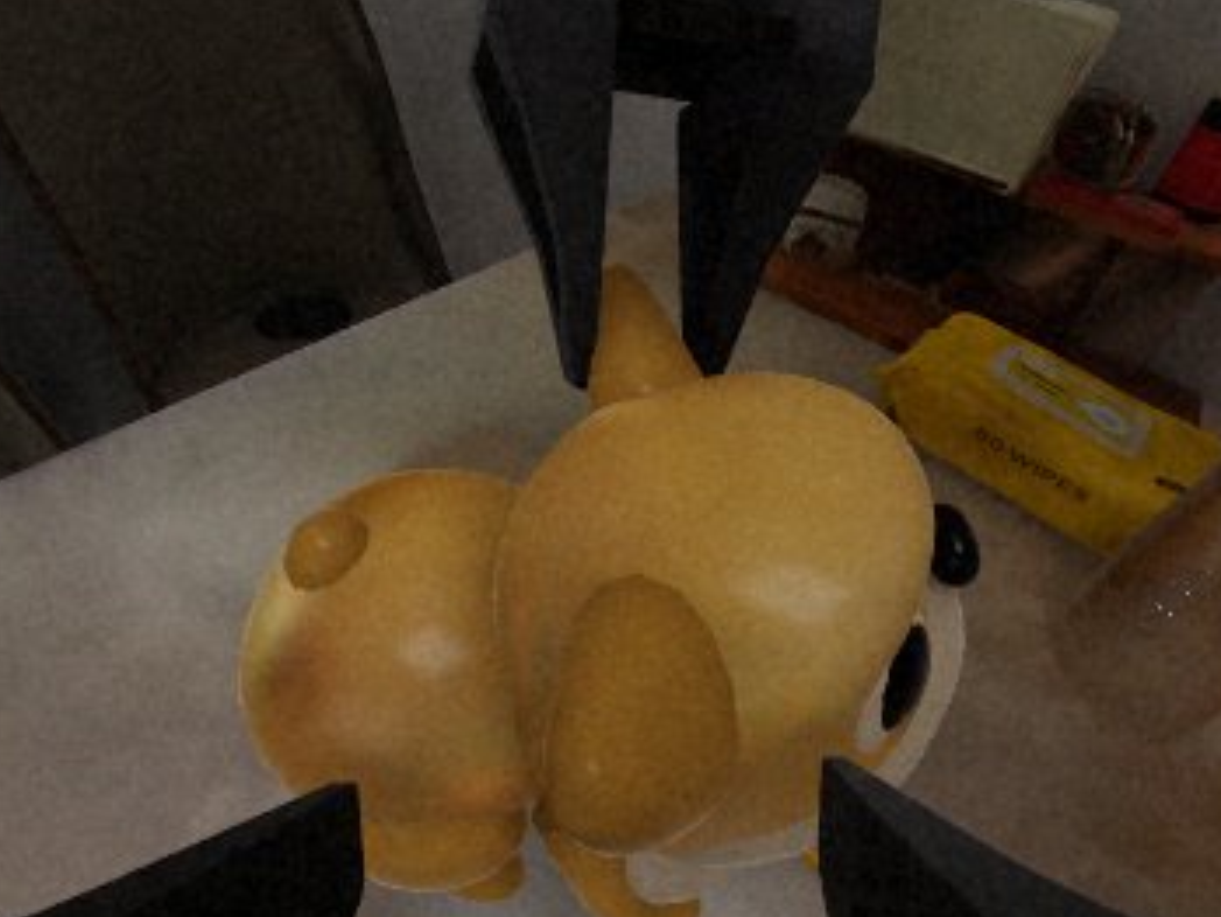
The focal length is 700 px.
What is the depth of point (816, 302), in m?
0.59
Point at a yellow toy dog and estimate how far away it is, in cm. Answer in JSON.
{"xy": [652, 715], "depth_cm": 8.7}
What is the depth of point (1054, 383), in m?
0.45
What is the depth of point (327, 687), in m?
0.12
